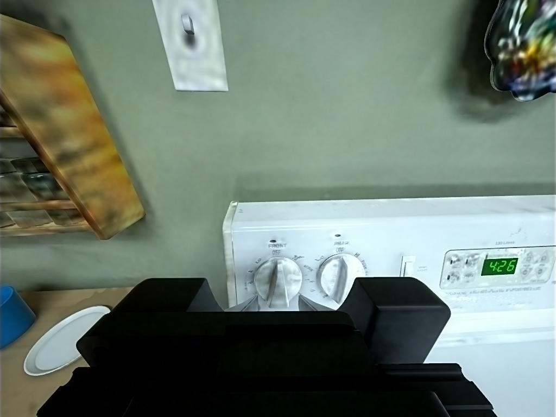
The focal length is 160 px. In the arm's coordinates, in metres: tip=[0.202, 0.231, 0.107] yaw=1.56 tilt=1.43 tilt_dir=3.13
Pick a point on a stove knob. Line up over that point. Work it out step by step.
Stove knob: pixel (275, 276)
Going straight down, the gripper lands at: (278, 375)
Gap right in the picture ≈ -0.003 m
Gap up in the picture ≈ 0.022 m
Picture right, in the arm's axes = (cos(yaw), sin(yaw)) = (cos(1.56), sin(1.56)) = (0.011, 1.000)
Picture up, in the arm's axes = (-sin(yaw), cos(yaw)) = (-1.000, 0.011)
Move = gap right × picture right + gap up × picture up = -0.003 × (0.011, 1.000) + 0.022 × (-1.000, 0.011) = (-0.022, -0.003) m
Target = tip + move = (0.202, 0.231) + (-0.022, -0.003) = (0.180, 0.228) m
Distance to move = √((-0.022)² + (-0.003)²) = 0.022 m
Already lined up (within 0.02 m)? 0.022 ≥ 0.02, so no
